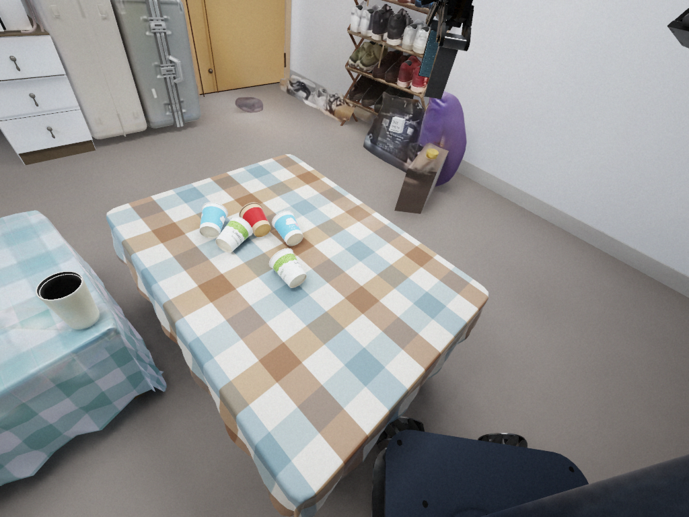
depth of the red paper cup located at (256, 214) (cm)	91.6
the blue white paper cup located at (281, 225) depth estimate (cm)	91.0
the white green paper cup located at (285, 268) depth (from camera) (cm)	80.0
